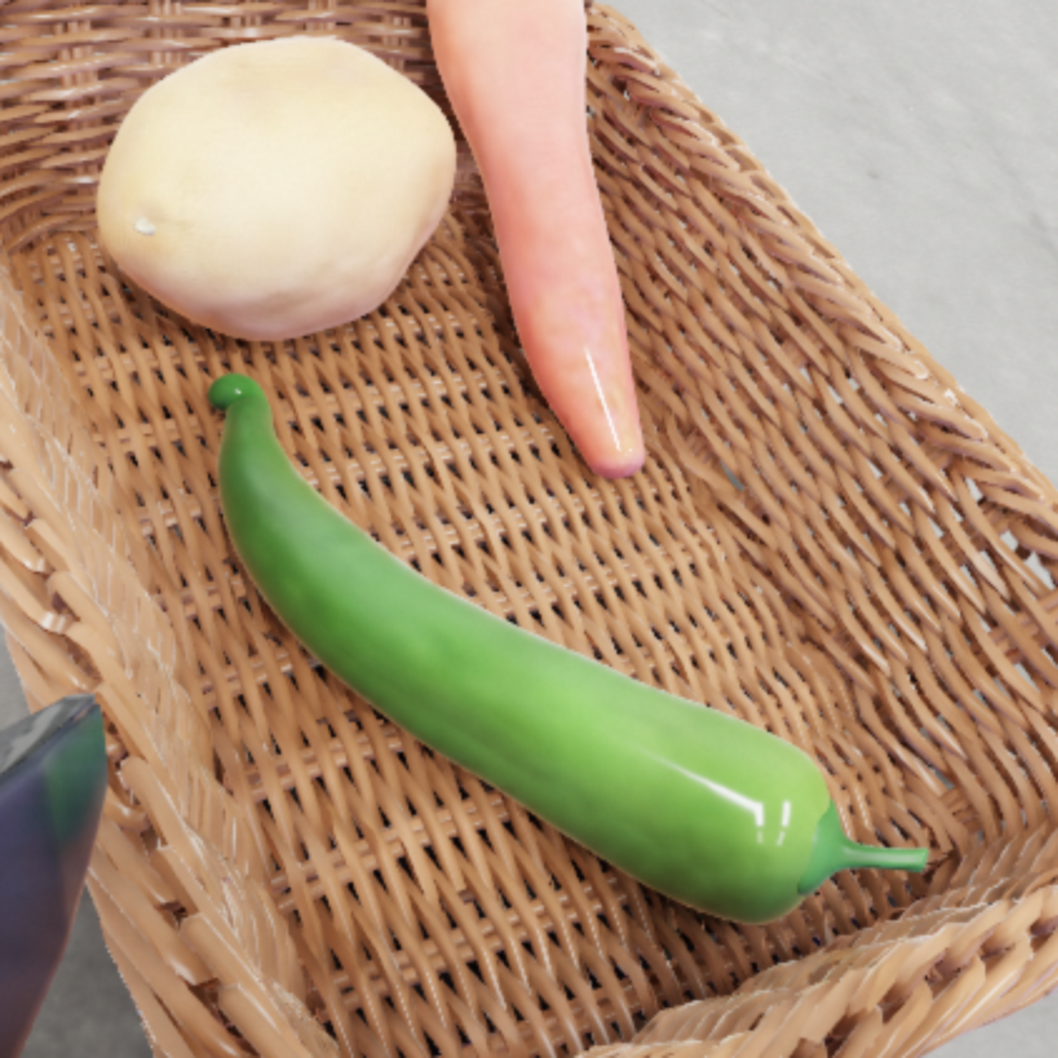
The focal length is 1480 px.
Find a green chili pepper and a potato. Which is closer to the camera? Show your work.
Green chili pepper: at (715, 780), depth ≈ 24.5 cm
Potato: at (339, 161), depth ≈ 30.6 cm
Depths: 24.5 < 30.6
Closer to the camera: green chili pepper
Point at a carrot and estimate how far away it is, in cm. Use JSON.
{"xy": [545, 231], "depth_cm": 33.7}
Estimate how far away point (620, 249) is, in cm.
37.5
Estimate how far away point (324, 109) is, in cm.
30.9
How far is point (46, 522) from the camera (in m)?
0.223
